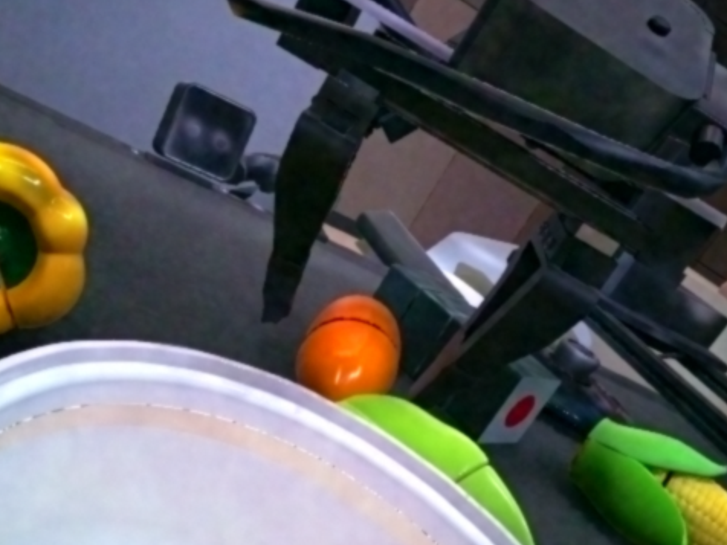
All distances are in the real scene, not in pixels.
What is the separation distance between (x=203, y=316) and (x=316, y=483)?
0.157 metres

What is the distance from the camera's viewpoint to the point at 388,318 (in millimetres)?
309

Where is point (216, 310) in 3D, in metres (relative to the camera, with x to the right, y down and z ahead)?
(-0.060, 0.016, 0.326)

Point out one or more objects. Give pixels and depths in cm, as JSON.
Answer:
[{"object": "grey-green block", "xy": [410, 284], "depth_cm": 38.5}, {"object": "orange carrot toy", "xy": [378, 313], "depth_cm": 30.5}, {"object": "grey-green sushi slice", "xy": [428, 315], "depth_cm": 37.6}, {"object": "orange bell pepper toy", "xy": [9, 182], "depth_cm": 20.4}]

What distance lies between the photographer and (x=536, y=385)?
355mm

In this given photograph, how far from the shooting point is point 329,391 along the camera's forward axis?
26.6cm

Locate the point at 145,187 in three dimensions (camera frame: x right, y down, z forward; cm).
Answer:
(-11.3, -4.4, 41.8)

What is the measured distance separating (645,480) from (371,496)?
0.673 ft

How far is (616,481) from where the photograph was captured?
0.339 meters

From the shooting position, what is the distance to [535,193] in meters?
0.264

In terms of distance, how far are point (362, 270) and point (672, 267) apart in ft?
0.858

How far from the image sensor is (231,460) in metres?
0.166

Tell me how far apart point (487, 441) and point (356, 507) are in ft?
0.651

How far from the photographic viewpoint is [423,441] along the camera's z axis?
8.48 inches

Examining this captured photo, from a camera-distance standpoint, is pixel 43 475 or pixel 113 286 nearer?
pixel 43 475

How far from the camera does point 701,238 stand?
260 mm

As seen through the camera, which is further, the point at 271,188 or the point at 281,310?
the point at 271,188

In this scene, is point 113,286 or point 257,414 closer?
point 257,414
